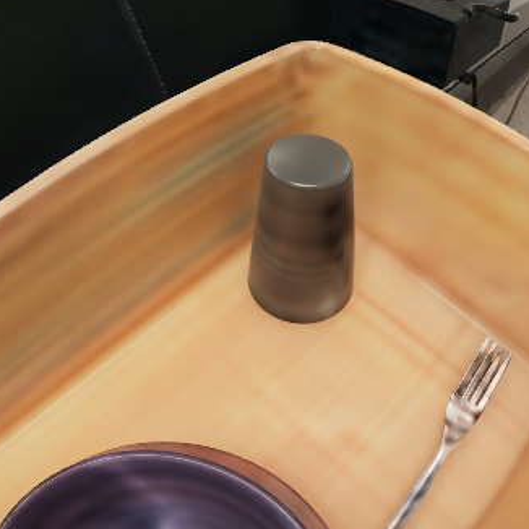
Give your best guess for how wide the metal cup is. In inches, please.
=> Approximately 2.3 inches.
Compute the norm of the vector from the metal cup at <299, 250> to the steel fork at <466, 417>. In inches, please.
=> Approximately 5.8 inches.
